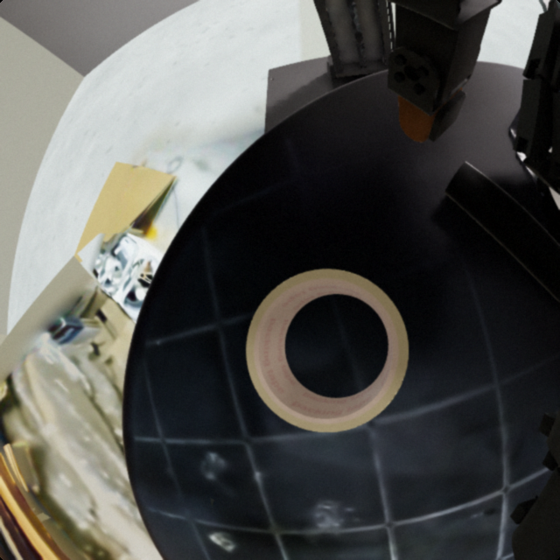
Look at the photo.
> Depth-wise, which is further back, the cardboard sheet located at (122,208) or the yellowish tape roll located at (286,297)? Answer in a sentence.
The cardboard sheet is further away.
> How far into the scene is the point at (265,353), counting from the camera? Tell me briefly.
About 166 millimeters from the camera.
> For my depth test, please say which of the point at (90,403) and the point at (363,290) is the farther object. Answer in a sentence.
The point at (90,403) is further.
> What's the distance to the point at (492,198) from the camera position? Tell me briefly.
About 135 millimeters from the camera.
